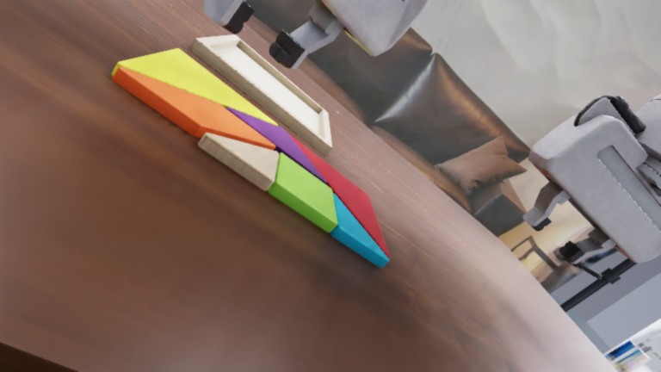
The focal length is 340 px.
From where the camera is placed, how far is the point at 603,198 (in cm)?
34.1

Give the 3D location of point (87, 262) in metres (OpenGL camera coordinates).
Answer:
(-0.068, -0.021, -0.095)

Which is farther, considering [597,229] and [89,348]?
[597,229]

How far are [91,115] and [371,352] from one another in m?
0.158

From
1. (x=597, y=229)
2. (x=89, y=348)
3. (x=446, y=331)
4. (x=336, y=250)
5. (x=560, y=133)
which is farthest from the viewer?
(x=597, y=229)

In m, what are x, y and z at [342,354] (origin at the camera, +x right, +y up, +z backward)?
(0.005, -0.069, -0.140)

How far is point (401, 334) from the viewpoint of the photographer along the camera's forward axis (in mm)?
185

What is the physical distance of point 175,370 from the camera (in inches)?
3.52

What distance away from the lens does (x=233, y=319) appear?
0.115 metres

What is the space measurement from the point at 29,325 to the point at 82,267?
19 millimetres

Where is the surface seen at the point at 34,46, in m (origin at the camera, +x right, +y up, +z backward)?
(-0.131, 0.062, -0.151)

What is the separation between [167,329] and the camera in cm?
9.6

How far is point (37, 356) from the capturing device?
0.073 m

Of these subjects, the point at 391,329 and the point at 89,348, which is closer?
the point at 89,348

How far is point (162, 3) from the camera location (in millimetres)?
352

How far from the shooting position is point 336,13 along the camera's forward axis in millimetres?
213

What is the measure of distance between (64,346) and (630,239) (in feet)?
1.577

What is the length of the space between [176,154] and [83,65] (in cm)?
6.4

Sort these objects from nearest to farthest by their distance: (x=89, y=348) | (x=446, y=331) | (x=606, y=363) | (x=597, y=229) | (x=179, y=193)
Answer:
(x=89, y=348)
(x=179, y=193)
(x=446, y=331)
(x=597, y=229)
(x=606, y=363)

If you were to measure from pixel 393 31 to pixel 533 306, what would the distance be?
1.609ft

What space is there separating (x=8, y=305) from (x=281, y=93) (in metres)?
0.363

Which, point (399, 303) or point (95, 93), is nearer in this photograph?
point (95, 93)

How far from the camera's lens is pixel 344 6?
0.210 meters
